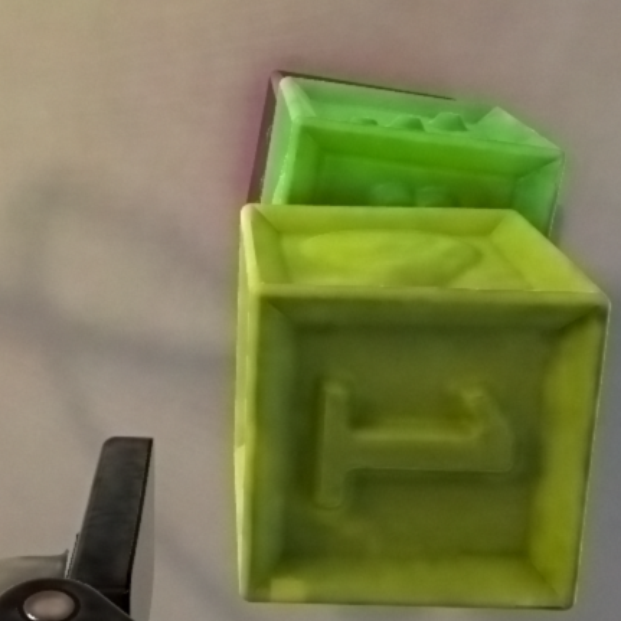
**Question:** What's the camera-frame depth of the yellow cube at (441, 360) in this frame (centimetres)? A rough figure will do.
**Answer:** Estimated at 18 centimetres.

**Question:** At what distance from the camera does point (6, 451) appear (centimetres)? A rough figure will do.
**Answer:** Looks like 35 centimetres.

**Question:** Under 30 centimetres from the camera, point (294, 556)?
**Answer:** Yes

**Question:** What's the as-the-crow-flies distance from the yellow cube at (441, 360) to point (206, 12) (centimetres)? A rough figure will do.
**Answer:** The distance is about 17 centimetres.

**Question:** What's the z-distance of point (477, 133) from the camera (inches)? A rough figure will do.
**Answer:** Its depth is about 10 inches.

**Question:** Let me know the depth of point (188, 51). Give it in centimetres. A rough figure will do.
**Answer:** Around 32 centimetres.

